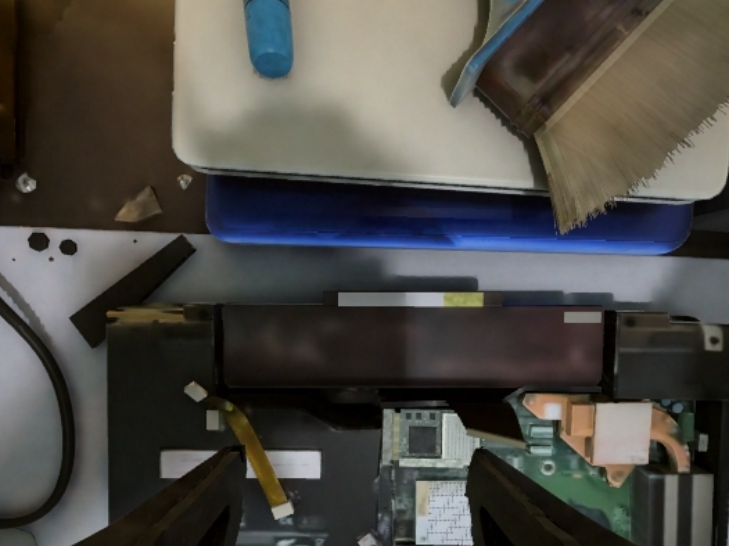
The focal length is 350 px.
Width of the dark long bar at (502, 336) greater than 4 in? Answer yes or no.
no
The black strip at (150, 277) and the blue black screwdriver at (276, 35): which is further from the camera?
the black strip
So how long's the dark long bar at (502, 336) in inches?
7.7 in
Range to the blue handled brush at (549, 51) in inches?
5.0 in
